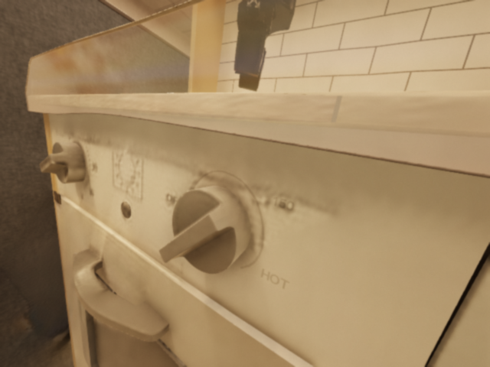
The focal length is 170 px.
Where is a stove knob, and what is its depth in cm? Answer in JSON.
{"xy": [209, 222], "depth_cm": 5.9}
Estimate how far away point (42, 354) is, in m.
0.346
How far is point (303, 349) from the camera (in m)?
0.073
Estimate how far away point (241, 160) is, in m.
0.076
